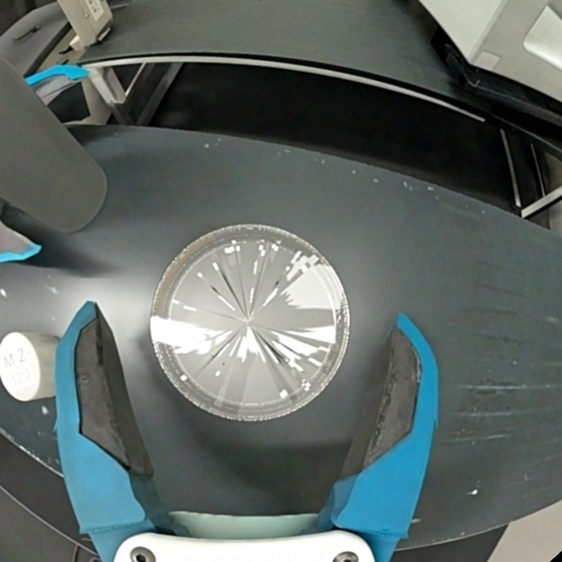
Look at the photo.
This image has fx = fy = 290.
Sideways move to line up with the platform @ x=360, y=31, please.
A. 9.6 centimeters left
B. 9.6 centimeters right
B

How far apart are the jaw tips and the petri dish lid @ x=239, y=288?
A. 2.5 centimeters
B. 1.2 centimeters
B

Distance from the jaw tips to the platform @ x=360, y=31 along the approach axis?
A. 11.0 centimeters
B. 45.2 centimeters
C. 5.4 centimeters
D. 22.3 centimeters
D

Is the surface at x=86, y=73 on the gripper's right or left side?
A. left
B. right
A

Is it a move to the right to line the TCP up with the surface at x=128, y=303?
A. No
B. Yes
A

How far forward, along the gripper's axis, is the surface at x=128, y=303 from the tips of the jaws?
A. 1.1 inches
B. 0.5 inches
B

